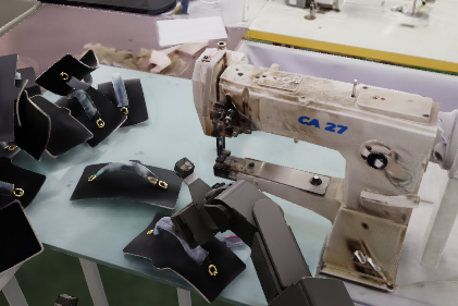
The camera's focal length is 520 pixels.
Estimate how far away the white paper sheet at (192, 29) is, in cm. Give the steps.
True span ~ 23.6 cm
Endpoints: (159, 33), (223, 26)
Apparent span = sqrt((223 - 159)**2 + (33 - 26)**2) = 64 px
Distance = focal length * true span / apparent span = 520 * 23.6 / 64 = 191.8 cm
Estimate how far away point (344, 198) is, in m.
1.015
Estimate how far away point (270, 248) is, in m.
0.731
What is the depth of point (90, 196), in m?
1.194
